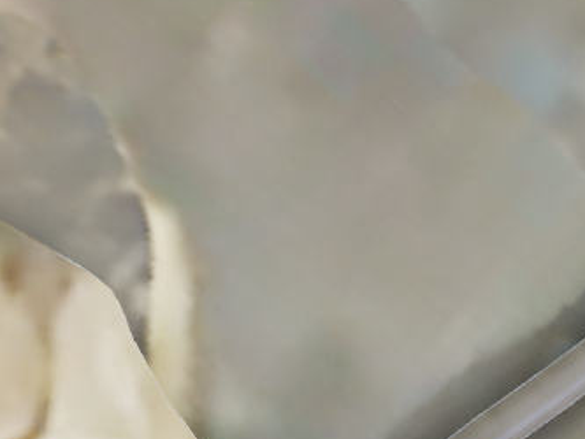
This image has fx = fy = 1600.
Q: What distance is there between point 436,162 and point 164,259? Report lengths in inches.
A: 1.8 inches
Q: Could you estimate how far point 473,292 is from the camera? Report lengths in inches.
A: 9.8 inches
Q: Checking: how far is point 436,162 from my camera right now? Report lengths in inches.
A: 10.2 inches
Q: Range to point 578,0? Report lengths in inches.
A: 10.8 inches
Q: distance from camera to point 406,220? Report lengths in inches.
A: 10.0 inches
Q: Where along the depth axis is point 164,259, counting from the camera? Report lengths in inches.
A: 9.9 inches
